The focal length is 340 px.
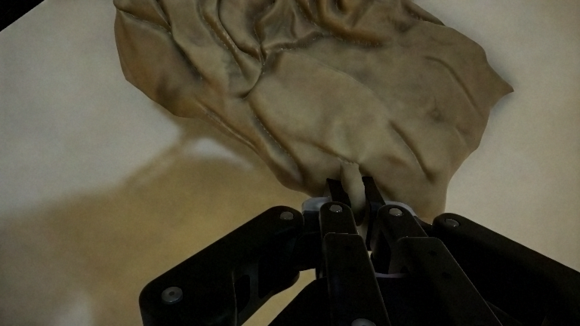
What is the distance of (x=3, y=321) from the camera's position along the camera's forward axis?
0.318m

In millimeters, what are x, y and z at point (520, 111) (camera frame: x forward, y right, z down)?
(250, 169, -38)

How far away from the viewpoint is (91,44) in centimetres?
23.0

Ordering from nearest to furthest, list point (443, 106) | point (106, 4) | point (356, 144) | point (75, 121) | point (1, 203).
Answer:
point (356, 144), point (443, 106), point (106, 4), point (75, 121), point (1, 203)

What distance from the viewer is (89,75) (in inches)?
9.33

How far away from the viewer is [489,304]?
8.8 centimetres

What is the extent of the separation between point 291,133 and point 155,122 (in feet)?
0.451

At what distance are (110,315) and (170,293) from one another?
0.294 meters

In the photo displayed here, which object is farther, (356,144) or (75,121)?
(75,121)

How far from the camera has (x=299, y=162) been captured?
160 millimetres

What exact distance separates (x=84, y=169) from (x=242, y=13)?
18.6 cm

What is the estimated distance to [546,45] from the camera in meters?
0.233

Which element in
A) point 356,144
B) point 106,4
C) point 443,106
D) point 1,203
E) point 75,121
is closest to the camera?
point 356,144

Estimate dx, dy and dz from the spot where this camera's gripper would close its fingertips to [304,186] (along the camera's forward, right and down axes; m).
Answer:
(-0.009, -0.020, -0.001)

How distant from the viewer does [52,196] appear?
0.890ft

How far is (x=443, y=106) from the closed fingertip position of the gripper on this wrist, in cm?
6.8

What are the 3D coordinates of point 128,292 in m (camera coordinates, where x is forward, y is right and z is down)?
(0.307, -0.146, 0.117)

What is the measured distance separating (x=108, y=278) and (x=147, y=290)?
0.262 meters

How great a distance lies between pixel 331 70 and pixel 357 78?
0.053 feet

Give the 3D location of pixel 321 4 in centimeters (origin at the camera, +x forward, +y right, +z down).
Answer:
(16.5, 1.5, -7.7)

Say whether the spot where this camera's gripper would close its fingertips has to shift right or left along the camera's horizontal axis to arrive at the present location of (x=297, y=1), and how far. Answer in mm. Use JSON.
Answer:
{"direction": "left", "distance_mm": 23}

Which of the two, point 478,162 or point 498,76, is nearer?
point 498,76

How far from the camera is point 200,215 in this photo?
279mm

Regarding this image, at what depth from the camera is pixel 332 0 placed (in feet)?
0.541

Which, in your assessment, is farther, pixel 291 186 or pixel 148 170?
pixel 148 170

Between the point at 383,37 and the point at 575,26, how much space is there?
6.29 inches

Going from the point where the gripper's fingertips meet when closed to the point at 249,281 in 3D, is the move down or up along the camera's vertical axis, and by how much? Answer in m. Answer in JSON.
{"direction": "down", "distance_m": 0.023}
